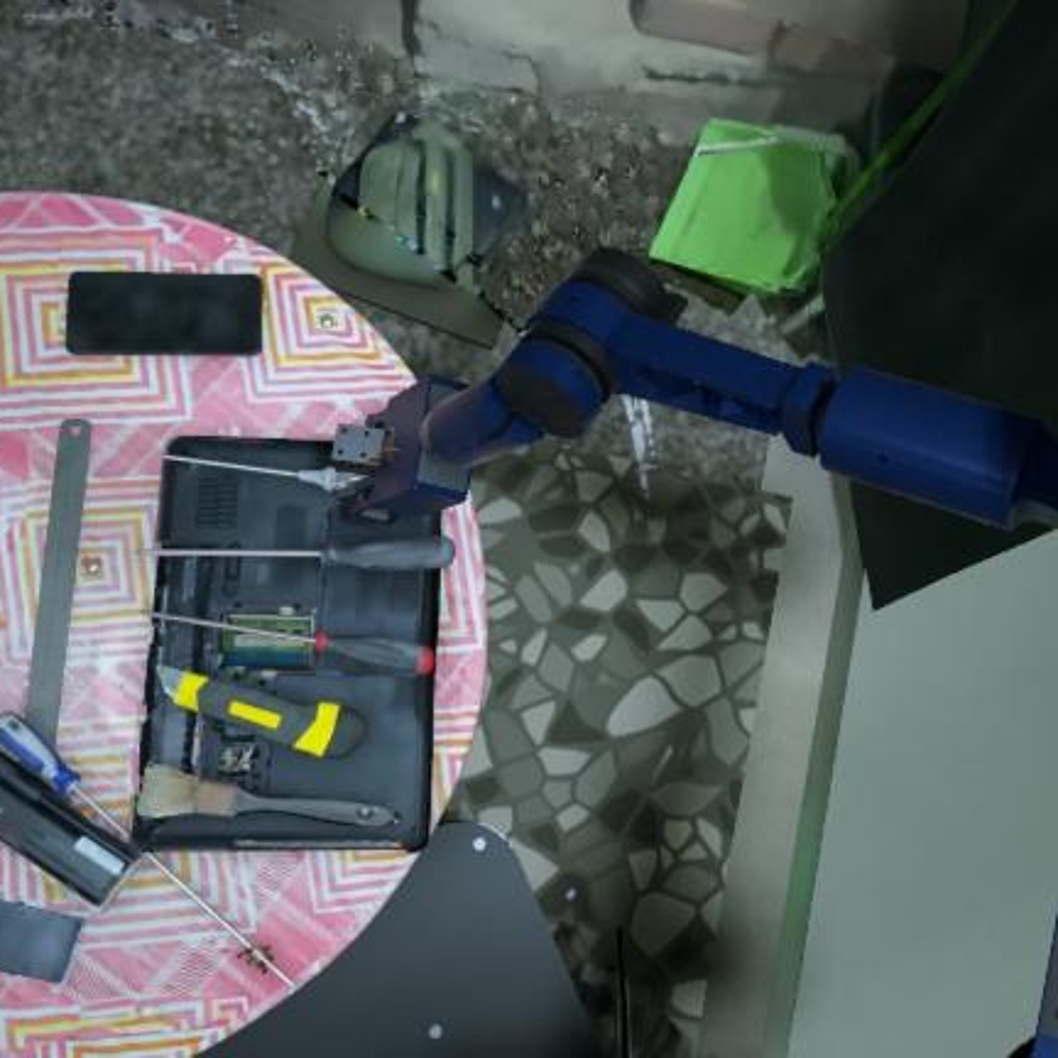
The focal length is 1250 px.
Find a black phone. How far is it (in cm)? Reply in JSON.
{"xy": [172, 314], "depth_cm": 107.5}
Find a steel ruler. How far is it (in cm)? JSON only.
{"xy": [79, 451], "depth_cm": 104.8}
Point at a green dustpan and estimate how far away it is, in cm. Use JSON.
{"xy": [765, 238], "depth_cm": 188.0}
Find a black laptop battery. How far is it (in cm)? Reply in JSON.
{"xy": [25, 833], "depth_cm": 96.4}
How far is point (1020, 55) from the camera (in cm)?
115.2
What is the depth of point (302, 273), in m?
1.109
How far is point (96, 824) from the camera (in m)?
0.984
